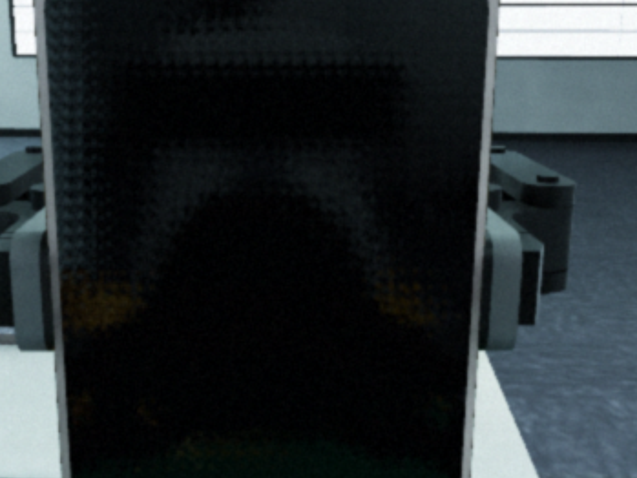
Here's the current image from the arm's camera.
What distance is there between the spot at pixel (95, 466) and the spot at pixel (375, 367)? Report lengths in cm.
5 cm
Which of these is closer to the viewer: the spot at pixel (95, 466) or the spot at pixel (479, 471)?
the spot at pixel (95, 466)
How far are the spot at pixel (479, 471) and the spot at pixel (296, 314) from each other? Report lengths in cm.
50 cm
